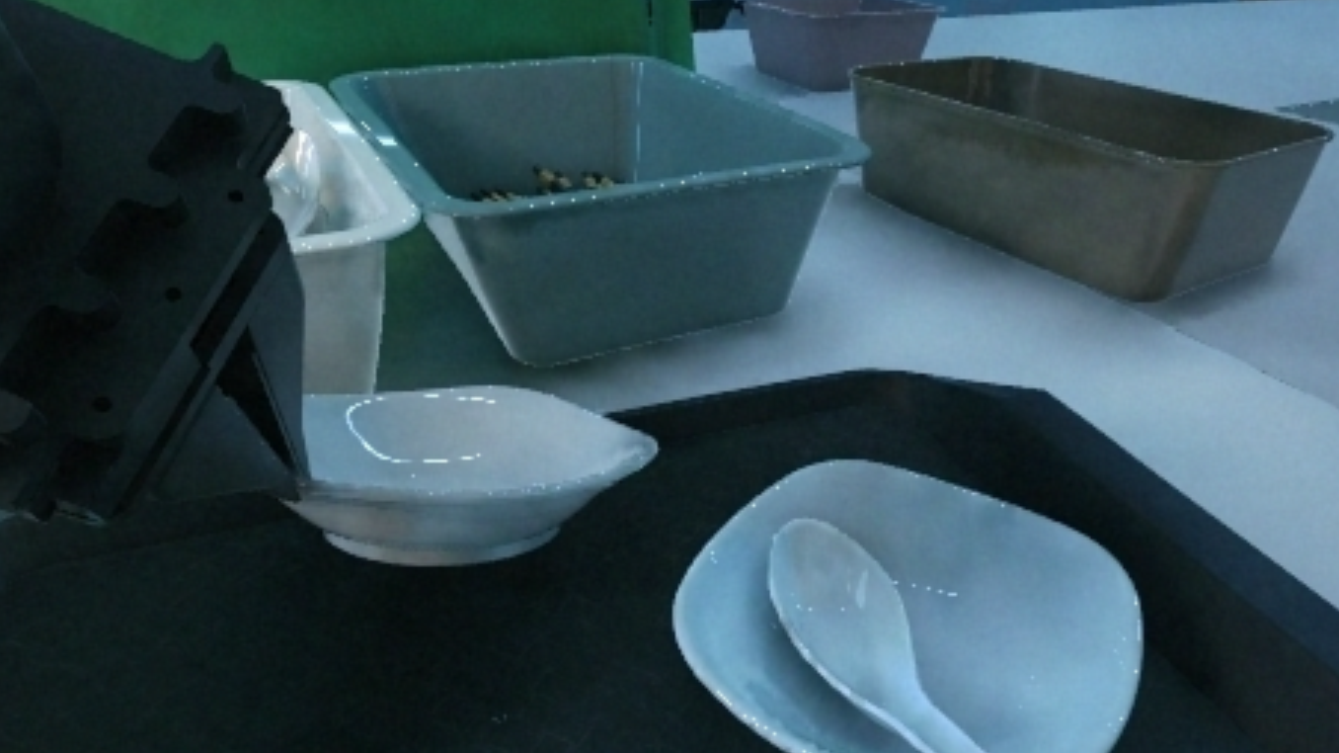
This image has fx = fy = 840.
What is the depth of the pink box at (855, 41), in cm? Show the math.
True span ≈ 21.4 cm
Endpoints: (749, 41), (926, 41)
Apparent span = 926 − 749 = 177 px
Distance = focal length × true span / apparent span = 840 × 21.4 / 177 = 101.6 cm
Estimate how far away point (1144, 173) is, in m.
0.47
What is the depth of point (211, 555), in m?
0.30
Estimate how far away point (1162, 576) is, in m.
0.28
